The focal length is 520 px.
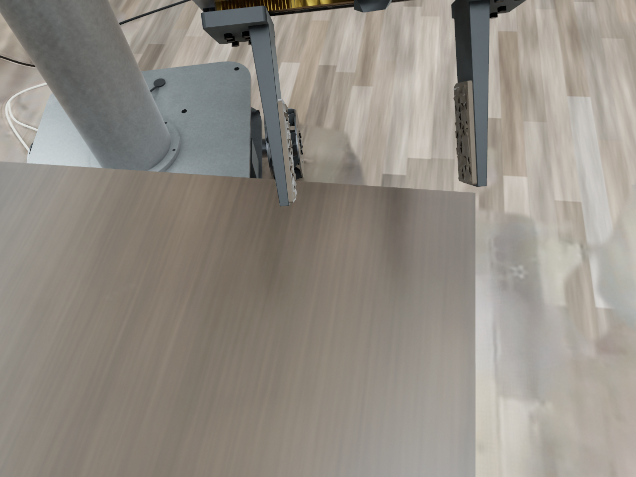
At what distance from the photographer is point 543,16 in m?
1.710

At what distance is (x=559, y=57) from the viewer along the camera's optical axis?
1.594 metres

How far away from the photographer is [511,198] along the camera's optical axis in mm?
1323

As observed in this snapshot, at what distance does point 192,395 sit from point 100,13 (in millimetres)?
706

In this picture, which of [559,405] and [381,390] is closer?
[381,390]

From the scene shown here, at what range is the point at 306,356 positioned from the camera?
1.184ft

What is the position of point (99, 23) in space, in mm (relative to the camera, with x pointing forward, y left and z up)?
(827, 345, 340)

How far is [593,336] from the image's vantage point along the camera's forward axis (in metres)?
1.106

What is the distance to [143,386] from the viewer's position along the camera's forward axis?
1.181ft

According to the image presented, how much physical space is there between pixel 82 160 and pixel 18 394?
33.60 inches

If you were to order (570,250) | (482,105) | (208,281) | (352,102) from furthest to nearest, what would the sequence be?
(352,102), (570,250), (208,281), (482,105)

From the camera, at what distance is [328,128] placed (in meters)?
1.520

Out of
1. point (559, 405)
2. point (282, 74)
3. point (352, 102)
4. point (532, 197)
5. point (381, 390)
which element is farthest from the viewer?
point (282, 74)

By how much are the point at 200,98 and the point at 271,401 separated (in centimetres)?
97.7

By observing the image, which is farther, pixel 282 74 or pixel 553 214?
pixel 282 74

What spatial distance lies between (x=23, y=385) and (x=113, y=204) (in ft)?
0.529

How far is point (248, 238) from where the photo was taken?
1.379 ft

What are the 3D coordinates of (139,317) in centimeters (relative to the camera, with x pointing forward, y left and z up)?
(39.0, 13.3, -5.9)

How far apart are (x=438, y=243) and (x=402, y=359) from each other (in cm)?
9.9

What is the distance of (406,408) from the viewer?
13.20 inches

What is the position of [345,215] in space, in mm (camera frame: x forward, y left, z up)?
(424, -22, 19)

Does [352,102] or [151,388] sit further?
[352,102]

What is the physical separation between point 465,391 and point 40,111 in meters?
1.746
